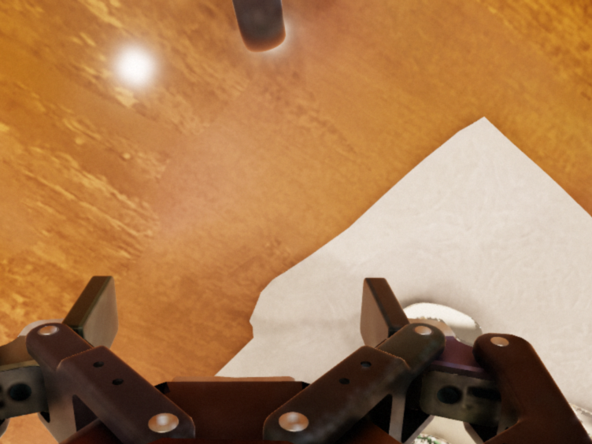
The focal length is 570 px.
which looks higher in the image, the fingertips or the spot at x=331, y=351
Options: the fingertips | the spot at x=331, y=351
the fingertips
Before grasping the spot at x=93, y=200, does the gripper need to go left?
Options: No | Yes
Yes
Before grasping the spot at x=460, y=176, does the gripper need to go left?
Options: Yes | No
No
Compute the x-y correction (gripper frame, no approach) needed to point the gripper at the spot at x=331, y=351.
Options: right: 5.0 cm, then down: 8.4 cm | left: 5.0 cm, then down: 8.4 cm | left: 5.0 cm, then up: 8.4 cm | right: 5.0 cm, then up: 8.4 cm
right: 5.0 cm, then down: 8.4 cm
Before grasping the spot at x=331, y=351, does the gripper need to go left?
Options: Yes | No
No
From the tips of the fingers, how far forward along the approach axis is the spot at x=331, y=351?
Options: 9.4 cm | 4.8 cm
9.4 cm
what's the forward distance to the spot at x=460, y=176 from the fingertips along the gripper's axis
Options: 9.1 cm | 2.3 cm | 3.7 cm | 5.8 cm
9.1 cm
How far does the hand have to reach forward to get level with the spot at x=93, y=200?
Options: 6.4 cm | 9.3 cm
9.3 cm
